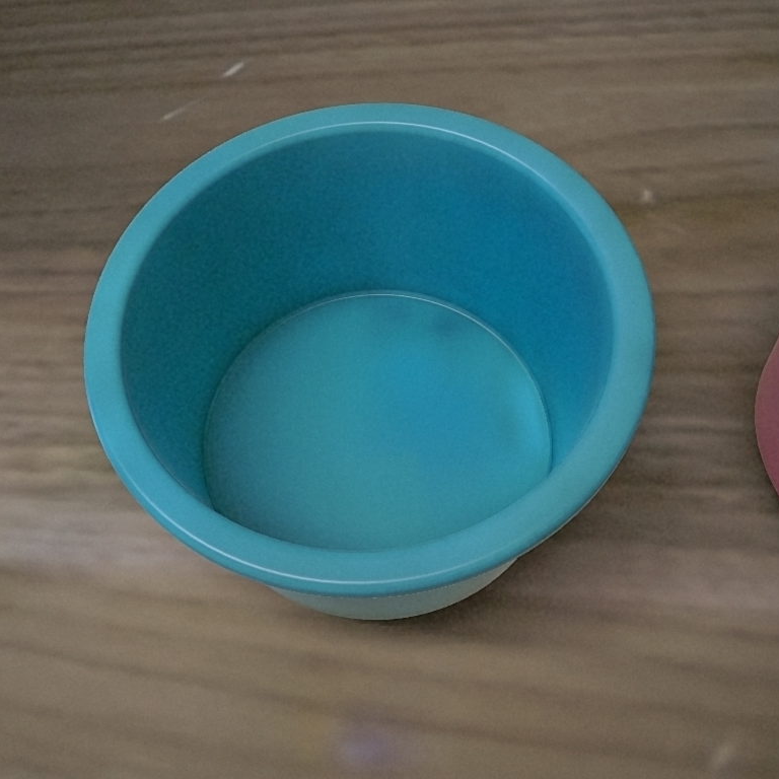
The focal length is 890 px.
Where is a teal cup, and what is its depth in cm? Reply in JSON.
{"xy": [341, 385], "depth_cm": 15.6}
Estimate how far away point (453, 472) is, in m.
0.146
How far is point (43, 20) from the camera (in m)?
0.220
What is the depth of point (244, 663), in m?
0.141
